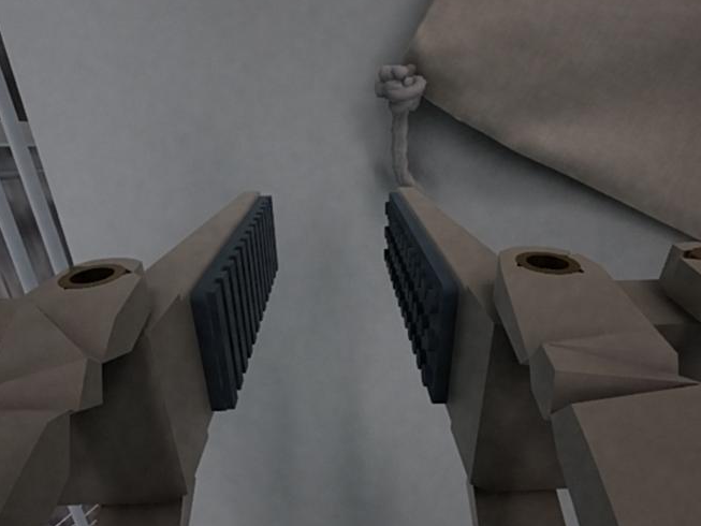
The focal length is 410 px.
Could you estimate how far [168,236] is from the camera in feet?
0.754

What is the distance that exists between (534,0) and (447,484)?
0.206 meters

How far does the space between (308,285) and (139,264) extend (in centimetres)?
16.3

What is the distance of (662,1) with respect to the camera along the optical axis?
0.124 metres

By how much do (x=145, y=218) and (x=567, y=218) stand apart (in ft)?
0.693

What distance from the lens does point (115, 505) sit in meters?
0.046

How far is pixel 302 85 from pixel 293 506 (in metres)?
0.238

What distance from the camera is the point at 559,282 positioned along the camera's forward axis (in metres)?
0.038

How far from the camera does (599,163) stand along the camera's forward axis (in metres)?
0.143

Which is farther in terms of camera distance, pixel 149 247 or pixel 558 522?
pixel 149 247

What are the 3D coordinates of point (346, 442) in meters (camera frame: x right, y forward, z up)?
(-0.003, 0.223, -0.099)

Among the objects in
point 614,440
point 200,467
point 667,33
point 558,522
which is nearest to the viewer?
point 614,440

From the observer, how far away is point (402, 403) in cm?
20.5

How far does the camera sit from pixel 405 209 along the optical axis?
0.281ft

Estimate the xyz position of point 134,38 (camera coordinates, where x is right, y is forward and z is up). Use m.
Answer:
(-0.106, 0.205, 0.110)

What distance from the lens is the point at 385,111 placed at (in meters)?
0.173

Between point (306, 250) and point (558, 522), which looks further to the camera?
point (306, 250)

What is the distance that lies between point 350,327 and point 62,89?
20.6 centimetres

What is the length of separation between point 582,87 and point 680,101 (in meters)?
0.032

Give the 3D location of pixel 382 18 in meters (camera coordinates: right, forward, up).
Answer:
(0.012, 0.164, 0.094)

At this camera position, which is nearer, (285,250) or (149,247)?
(285,250)

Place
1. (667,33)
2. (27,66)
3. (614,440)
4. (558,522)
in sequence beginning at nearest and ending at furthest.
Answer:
(614,440) < (558,522) < (667,33) < (27,66)

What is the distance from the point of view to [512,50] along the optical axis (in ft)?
0.428
